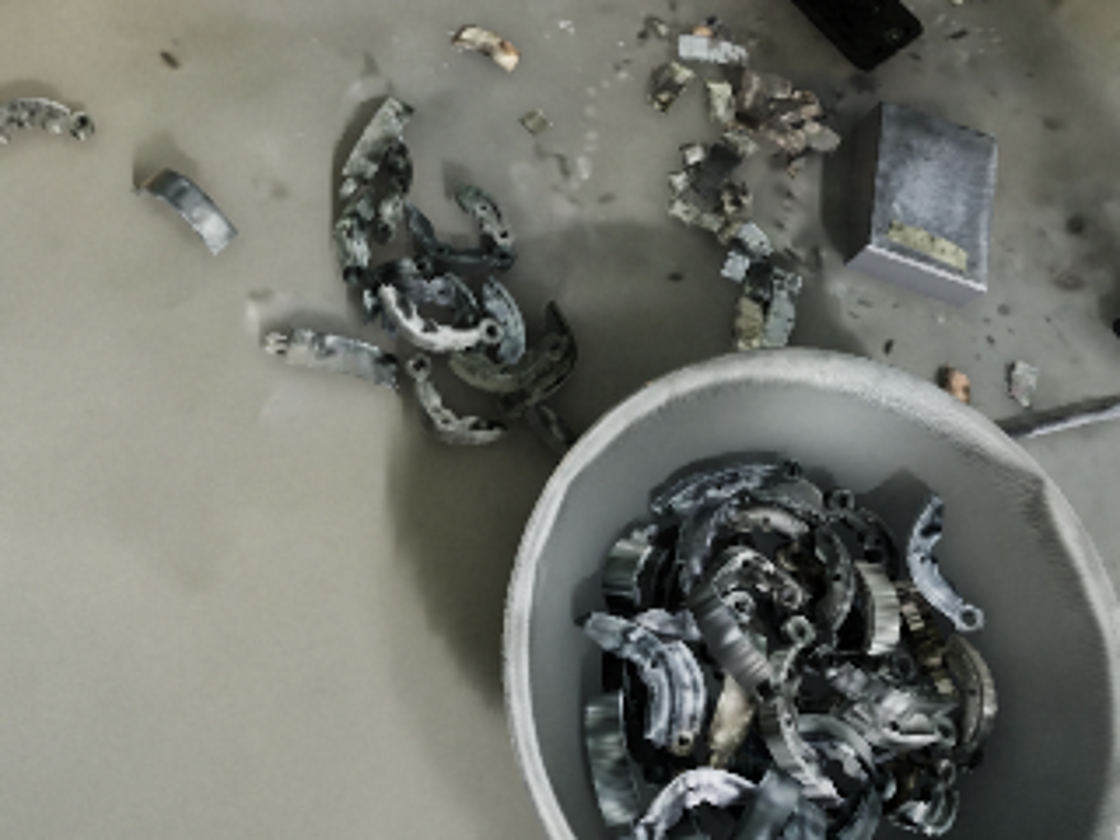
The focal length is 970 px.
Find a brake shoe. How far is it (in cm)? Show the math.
Position in the image: (978, 729)
Edge pixels: (973, 644), (973, 769)
Apparent span = 769 - 644 = 125 px
Physical span ≈ 7.0 cm
Depth = focal length · physical span / apparent span = 970 · 7.0 / 125 = 54.3 cm
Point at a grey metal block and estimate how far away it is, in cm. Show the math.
Position in the image: (922, 159)
Edge pixels: (913, 290), (932, 116)
Apparent span = √((932 - 913)² + (290 - 116)²) = 175 px
Physical span ≈ 13.6 cm
Depth = focal length · physical span / apparent span = 970 · 13.6 / 175 = 75.4 cm
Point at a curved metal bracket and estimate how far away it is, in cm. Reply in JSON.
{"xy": [428, 397], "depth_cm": 62.6}
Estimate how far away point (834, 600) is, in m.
0.59
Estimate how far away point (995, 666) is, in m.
0.59
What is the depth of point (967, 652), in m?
0.58
